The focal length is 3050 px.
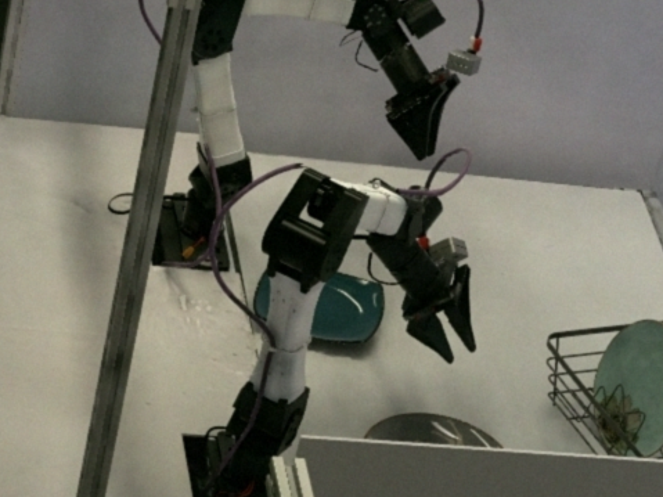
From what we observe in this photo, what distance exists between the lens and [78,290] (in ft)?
14.475

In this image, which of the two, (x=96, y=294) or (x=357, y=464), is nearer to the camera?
(x=357, y=464)

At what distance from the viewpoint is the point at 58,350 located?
14.023 feet

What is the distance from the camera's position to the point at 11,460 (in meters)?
4.042

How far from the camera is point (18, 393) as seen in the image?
164.19 inches

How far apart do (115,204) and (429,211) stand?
631mm

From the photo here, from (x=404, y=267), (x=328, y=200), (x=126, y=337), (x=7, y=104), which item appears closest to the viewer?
(x=126, y=337)

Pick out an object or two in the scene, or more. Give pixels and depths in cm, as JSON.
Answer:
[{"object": "black wire dish rack", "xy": [583, 406], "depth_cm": 427.2}]

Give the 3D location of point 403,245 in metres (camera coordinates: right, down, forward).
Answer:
(0.098, -0.004, 4.166)

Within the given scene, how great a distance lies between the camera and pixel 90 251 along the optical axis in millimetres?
4504

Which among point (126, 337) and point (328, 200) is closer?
point (126, 337)

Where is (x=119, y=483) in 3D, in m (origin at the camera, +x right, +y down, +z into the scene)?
(-0.281, 0.313, 4.044)

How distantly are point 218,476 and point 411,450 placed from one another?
1488mm

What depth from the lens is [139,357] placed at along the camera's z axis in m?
4.298

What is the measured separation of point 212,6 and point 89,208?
1.434 ft

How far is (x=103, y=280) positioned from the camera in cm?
444.6

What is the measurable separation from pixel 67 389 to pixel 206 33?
554mm

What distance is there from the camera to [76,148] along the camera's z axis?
15.556 ft
